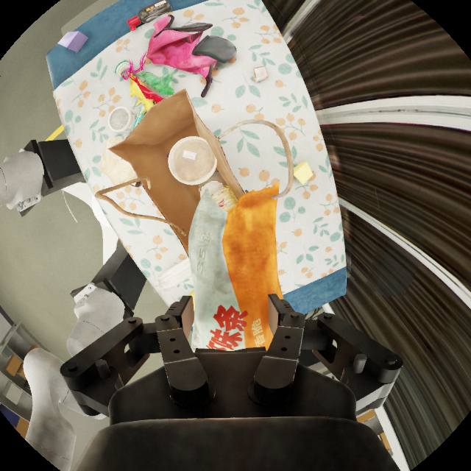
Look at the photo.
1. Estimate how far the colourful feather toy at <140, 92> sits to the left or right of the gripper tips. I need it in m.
Left by 0.192 m
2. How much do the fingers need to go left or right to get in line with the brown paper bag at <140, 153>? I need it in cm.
Left by 14.0 cm
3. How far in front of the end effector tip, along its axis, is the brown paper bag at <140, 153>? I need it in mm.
146 mm
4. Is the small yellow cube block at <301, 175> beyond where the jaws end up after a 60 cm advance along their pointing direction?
Nope
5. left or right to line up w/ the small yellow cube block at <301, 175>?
Right
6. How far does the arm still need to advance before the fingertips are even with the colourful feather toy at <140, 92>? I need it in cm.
21.0 cm
